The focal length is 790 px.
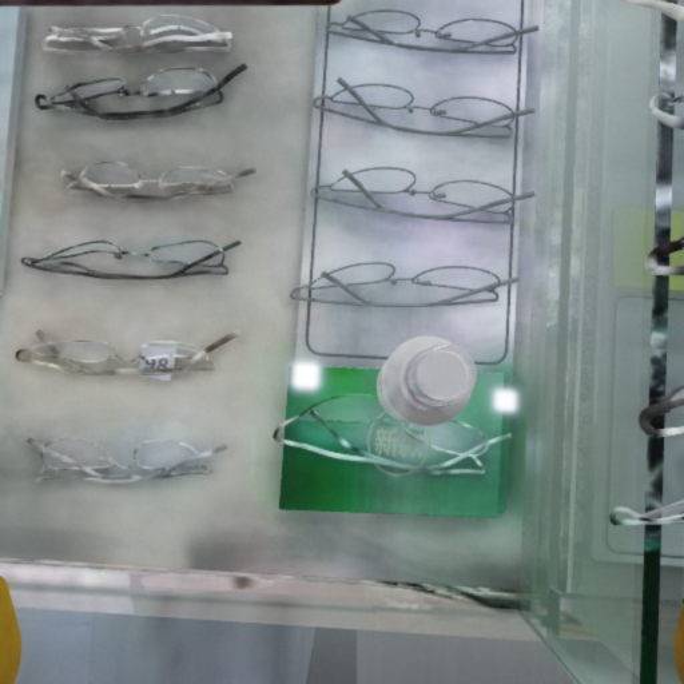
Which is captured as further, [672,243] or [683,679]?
[672,243]

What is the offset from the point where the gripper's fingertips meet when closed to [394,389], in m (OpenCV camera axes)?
(0.016, -0.017, 0.149)

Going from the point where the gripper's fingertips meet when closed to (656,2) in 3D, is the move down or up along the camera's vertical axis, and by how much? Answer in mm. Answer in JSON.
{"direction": "up", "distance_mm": 171}

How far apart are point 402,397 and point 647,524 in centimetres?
12.9

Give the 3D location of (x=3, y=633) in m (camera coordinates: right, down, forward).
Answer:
(-0.040, 0.034, 0.093)

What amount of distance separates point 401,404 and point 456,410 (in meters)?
0.02

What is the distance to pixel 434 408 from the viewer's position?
0.23 metres

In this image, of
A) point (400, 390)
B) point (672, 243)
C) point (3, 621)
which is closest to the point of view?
point (3, 621)

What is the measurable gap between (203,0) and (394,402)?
0.19m

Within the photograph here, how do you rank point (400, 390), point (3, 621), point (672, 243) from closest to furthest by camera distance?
point (3, 621) → point (400, 390) → point (672, 243)

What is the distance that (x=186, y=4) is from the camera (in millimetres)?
331

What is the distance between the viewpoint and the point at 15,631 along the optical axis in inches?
3.79

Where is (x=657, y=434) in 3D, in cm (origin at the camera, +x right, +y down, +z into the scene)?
(12.3, 3.6, 30.7)

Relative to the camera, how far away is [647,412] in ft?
1.00

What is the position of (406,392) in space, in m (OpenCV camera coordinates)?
(0.019, 0.014, 0.227)

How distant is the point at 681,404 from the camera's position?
29.9 centimetres

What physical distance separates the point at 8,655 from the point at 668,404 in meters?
0.27

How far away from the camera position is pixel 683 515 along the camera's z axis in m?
0.28

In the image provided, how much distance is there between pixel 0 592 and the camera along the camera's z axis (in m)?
0.09

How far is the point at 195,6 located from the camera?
332 millimetres

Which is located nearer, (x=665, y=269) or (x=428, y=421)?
(x=428, y=421)

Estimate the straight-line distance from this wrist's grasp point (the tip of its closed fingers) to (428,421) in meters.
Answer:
0.15

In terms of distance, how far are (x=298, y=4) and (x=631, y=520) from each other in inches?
9.77

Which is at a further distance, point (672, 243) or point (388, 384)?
point (672, 243)

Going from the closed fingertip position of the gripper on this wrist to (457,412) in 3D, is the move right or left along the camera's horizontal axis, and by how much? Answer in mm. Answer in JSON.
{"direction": "right", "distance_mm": 36}

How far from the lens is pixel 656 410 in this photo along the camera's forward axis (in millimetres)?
305

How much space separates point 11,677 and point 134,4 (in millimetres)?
301
